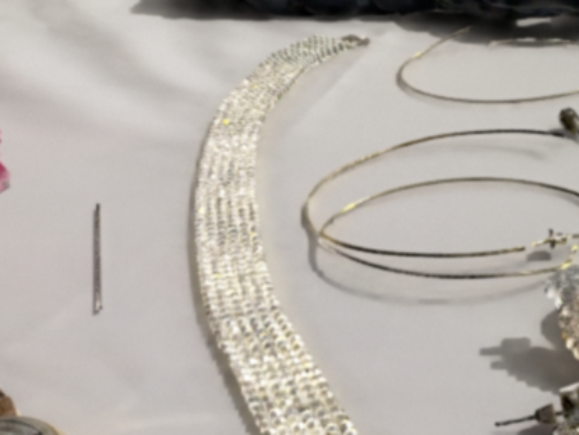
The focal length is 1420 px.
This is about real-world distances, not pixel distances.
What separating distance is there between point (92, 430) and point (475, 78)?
0.204 m

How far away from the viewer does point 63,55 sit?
0.486 metres

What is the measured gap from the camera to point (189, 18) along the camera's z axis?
0.515 metres

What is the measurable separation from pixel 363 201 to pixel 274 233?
0.024 m

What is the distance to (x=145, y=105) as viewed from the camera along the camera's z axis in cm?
42.2

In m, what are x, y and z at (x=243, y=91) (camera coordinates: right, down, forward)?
(-0.014, -0.037, 0.417)

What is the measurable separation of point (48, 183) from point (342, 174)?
0.077 m

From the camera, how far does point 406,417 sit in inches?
9.69

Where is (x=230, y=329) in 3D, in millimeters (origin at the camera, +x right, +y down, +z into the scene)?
(-11, 22, 276)

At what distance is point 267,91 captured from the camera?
0.415 metres

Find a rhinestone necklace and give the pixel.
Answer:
[251,101]

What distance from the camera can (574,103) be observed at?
389 millimetres

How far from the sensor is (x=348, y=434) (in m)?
0.237

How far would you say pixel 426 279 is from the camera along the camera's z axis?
296mm
